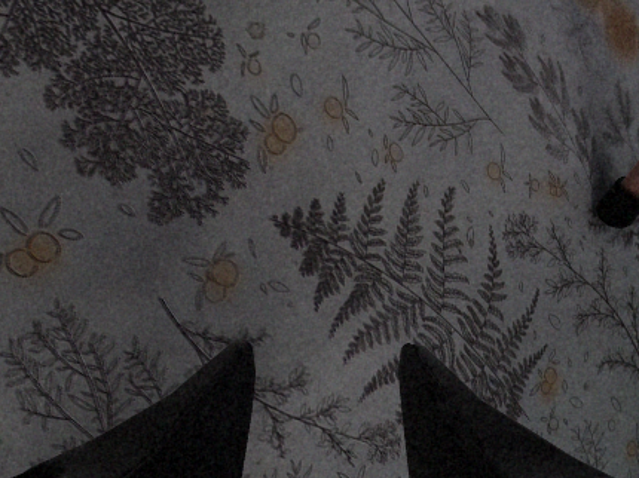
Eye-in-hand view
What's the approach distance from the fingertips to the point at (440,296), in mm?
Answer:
89 mm.
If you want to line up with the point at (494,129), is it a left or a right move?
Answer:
Right.
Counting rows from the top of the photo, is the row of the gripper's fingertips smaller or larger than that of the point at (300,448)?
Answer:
Smaller.
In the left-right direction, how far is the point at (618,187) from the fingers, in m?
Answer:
Right by 0.142 m.
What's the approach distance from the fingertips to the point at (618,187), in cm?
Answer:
15.1 cm.
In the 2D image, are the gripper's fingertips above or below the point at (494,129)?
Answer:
Below.
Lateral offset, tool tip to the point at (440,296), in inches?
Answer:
Right by 2.0 in.
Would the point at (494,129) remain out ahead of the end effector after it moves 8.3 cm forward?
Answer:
Yes.
